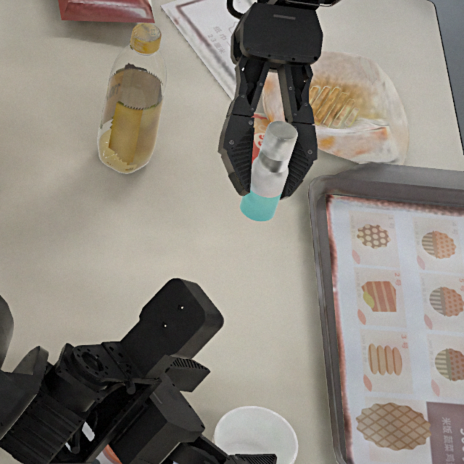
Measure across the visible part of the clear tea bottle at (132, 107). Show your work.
Physical size ~ 6.1 cm
Edges: (104, 102), (160, 113)
Size in pixels = sqrt((160 - 104)**2 + (113 - 102)**2) = 57 px
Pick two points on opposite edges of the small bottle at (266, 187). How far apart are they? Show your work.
Physical size ~ 3.2 cm
Edges: (250, 182), (281, 192)
Size in pixels = sqrt((281 - 250)**2 + (192 - 182)**2) = 33 px
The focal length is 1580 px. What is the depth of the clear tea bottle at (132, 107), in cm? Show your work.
Distance from the camera = focal length * physical size / size in pixels = 1580 * 6.1 / 57 = 169.1 cm
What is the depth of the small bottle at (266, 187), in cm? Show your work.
Distance from the camera = focal length * physical size / size in pixels = 1580 * 3.2 / 33 = 153.2 cm
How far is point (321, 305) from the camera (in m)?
1.64
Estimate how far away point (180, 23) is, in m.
1.92
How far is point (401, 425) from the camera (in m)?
1.57
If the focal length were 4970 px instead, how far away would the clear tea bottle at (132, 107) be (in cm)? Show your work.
Distance from the camera = focal length * physical size / size in pixels = 4970 * 6.1 / 57 = 531.9 cm
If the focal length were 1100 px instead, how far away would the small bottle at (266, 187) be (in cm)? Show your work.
Distance from the camera = focal length * physical size / size in pixels = 1100 * 3.2 / 33 = 106.7 cm
